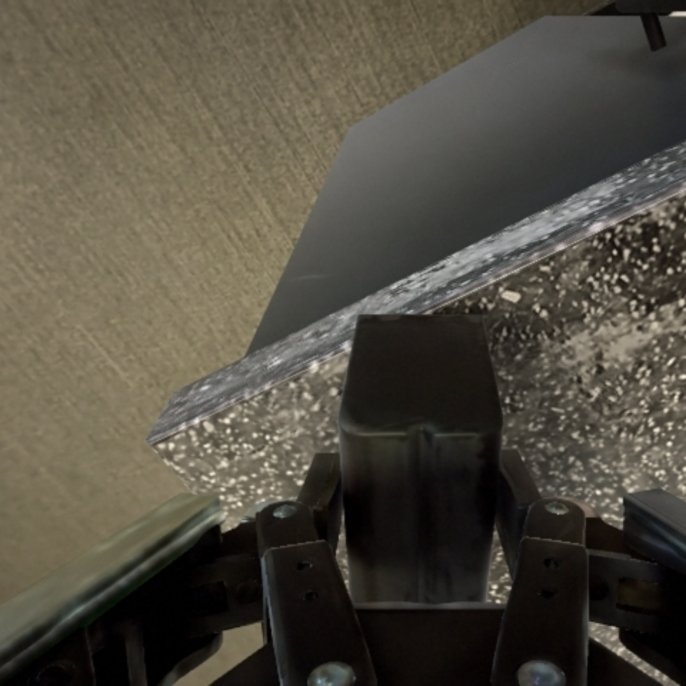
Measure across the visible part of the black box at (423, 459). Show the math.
Real span ≈ 3.7 cm
Edge pixels: (340, 459), (500, 459)
Apparent span = 500 − 340 = 160 px
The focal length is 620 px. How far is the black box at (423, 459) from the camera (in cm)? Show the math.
Depth = focal length × real span ÷ apparent span = 620 × 3.7 ÷ 160 = 14.3 cm
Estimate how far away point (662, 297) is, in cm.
20.0
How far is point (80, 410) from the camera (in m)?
1.254
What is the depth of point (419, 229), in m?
0.326
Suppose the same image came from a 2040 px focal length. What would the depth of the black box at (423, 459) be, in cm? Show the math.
Depth = focal length × real span ÷ apparent span = 2040 × 3.7 ÷ 160 = 47.2 cm
